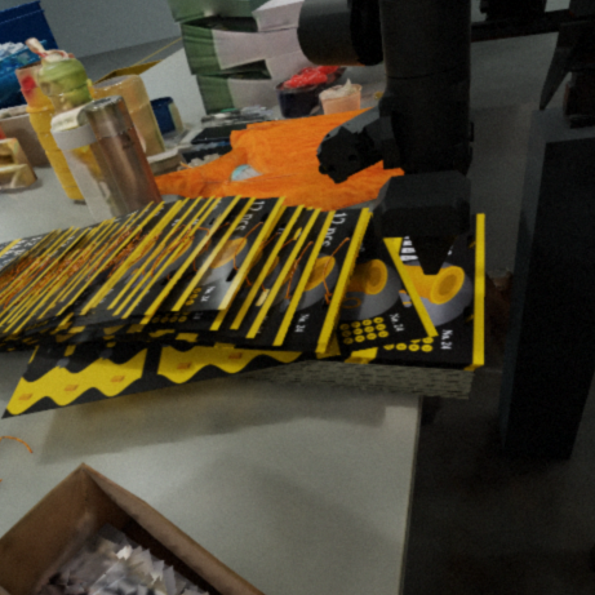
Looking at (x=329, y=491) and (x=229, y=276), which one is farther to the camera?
(x=229, y=276)

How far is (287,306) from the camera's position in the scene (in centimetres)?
44.3

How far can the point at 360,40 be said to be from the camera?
0.370 meters

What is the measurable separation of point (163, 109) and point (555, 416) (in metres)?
1.103

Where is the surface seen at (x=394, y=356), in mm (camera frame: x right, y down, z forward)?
(78, 49, 398)

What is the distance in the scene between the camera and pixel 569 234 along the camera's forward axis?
834 mm

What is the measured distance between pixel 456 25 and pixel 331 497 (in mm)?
326

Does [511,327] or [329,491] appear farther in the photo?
[511,327]

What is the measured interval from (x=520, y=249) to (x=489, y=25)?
50.7 cm

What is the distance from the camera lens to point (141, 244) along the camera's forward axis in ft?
1.829

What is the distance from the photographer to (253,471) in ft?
1.247

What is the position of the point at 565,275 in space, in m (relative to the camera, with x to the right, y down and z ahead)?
(0.460, -0.035, 0.880)

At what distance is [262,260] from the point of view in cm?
50.7

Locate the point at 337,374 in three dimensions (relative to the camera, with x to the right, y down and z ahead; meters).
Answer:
(0.034, 0.068, 0.425)

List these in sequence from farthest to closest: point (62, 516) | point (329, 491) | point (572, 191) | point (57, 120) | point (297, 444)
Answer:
point (572, 191) > point (57, 120) > point (297, 444) > point (329, 491) > point (62, 516)

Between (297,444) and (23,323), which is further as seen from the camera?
(23,323)

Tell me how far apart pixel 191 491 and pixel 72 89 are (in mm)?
631

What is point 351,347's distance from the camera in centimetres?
41.4

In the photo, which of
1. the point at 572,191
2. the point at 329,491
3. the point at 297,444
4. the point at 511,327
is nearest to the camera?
the point at 329,491

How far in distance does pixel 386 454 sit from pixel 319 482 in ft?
0.182

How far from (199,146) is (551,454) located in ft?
3.499

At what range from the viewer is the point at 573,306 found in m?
0.914

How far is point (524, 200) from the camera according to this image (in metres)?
0.928
